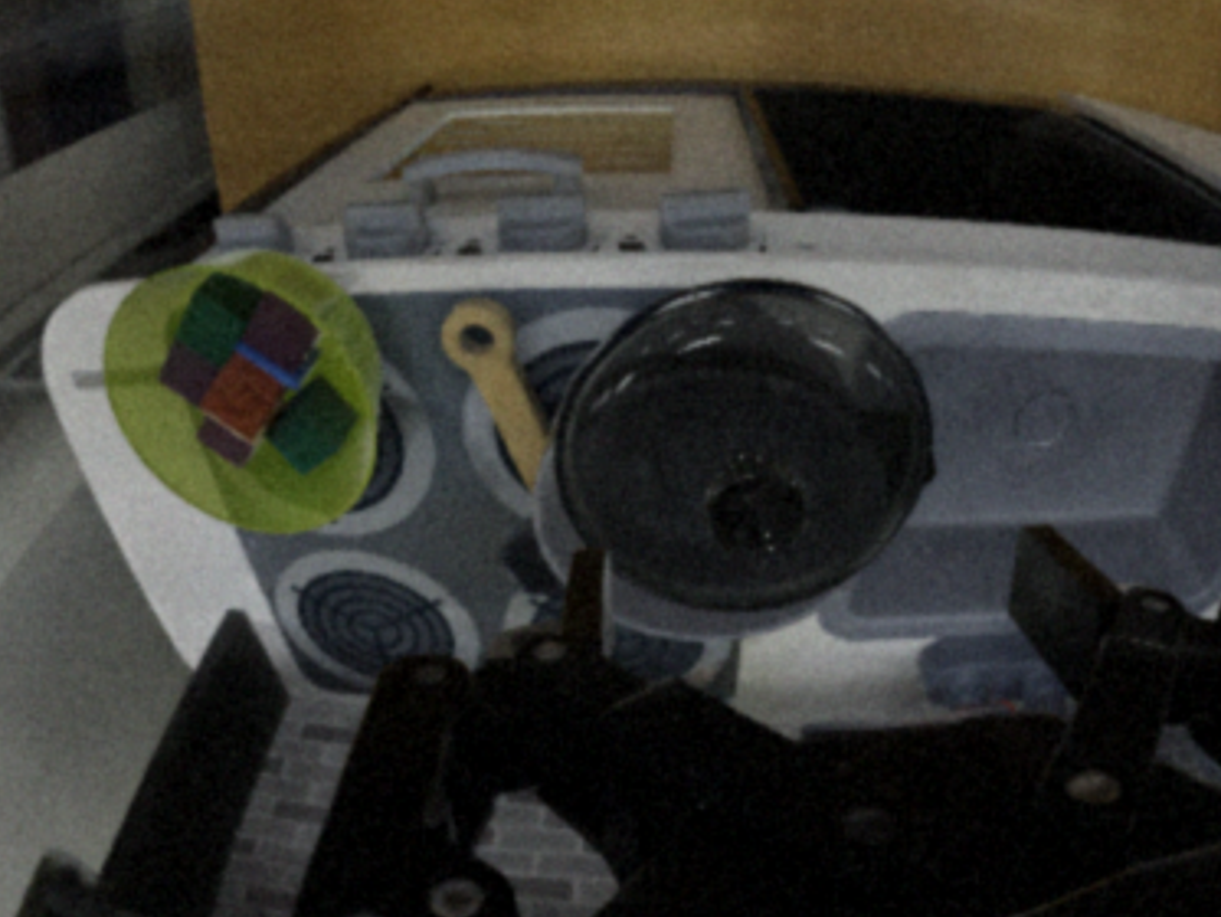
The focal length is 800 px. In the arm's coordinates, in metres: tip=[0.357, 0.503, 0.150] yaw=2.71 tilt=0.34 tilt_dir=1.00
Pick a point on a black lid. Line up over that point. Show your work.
Black lid: pixel (728, 394)
Where the gripper would land: (781, 399)
Error right in the image ≈ -0.015 m
Error up in the image ≈ 0.002 m
Image right, in the arm's axes = (cos(yaw), sin(yaw)) = (cos(2.71), sin(2.71)) = (-0.908, 0.418)
Image up, in the arm's axes = (-sin(yaw), cos(yaw)) = (-0.418, -0.908)
Move = error right * image right + error up * image up = -0.015 * (-0.908, 0.418) + 0.002 * (-0.418, -0.908) = (0.013, -0.008) m
Target = tip + move = (0.357, 0.503) + (0.013, -0.008) = (0.370, 0.495) m
Length of the move = sqrt(0.013^2 + (-0.008)^2) = 0.015 m
Lined up to begin with (within 0.02 m)? 0.015 < 0.02, so yes
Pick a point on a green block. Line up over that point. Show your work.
Green block: pixel (309, 430)
Where the gripper would land: (781, 399)
Error right in the image ≈ -0.174 m
Error up in the image ≈ -0.040 m
Image right, in the arm's axes = (cos(yaw), sin(yaw)) = (cos(2.71), sin(2.71)) = (-0.908, 0.418)
Image up, in the arm's axes = (-sin(yaw), cos(yaw)) = (-0.418, -0.908)
Move = error right * image right + error up * image up = -0.174 * (-0.908, 0.418) + (-0.040) * (-0.418, -0.908) = (0.175, -0.036) m
Target = tip + move = (0.357, 0.503) + (0.175, -0.036) = (0.532, 0.467) m
Length of the move = sqrt(0.175^2 + (-0.036)^2) = 0.179 m
Lined up to begin with (within 0.02 m)? 0.179 >= 0.02, so no
